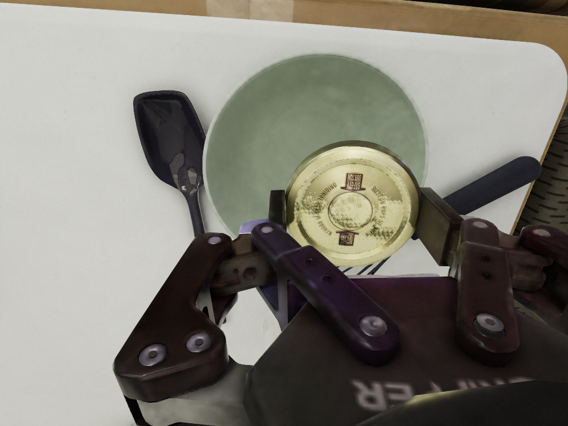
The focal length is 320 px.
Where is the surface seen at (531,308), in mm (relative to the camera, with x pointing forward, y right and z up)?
(115, 88, -34)

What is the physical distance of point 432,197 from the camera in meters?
0.146

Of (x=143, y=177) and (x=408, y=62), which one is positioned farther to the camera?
(x=143, y=177)

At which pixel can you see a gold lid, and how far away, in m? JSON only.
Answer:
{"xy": [375, 195], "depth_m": 0.152}

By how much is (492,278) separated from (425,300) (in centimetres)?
1.8

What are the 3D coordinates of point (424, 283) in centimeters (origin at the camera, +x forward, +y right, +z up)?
(9.4, 4.1, -2.0)

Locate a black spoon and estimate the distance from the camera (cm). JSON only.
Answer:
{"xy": [179, 156], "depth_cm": 27.6}

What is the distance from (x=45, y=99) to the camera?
257 mm

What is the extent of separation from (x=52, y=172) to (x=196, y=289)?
26.9cm

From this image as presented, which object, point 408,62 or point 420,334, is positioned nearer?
point 420,334

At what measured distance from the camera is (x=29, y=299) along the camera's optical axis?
342mm

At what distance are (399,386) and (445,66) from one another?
265 mm

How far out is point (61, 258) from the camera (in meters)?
0.321

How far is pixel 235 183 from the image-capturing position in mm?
255

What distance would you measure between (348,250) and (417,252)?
19.5 centimetres

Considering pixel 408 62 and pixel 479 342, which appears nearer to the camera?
pixel 479 342

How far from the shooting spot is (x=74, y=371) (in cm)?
39.2

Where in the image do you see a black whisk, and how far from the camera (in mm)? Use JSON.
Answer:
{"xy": [520, 171], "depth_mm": 273}

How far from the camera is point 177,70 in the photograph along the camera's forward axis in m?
0.251

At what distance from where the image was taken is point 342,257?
0.169 meters
